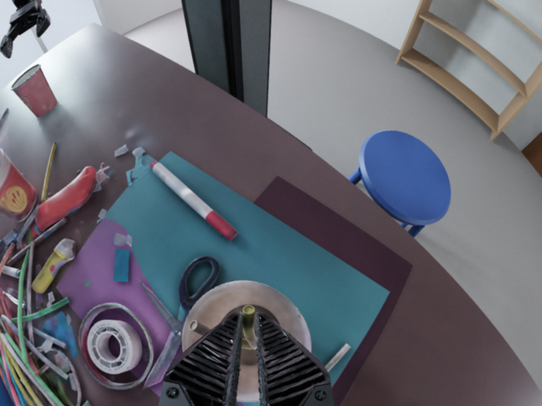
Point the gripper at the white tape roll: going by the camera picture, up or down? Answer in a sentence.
Go down to aim at the white tape roll.

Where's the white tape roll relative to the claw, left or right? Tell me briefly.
My answer: left.

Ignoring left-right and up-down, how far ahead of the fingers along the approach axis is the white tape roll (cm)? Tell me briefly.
Around 1.8 centimeters forward.

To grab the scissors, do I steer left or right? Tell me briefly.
Looks like left.

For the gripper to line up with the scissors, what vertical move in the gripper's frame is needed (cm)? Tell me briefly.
8.7 centimeters down relative to the gripper axis.

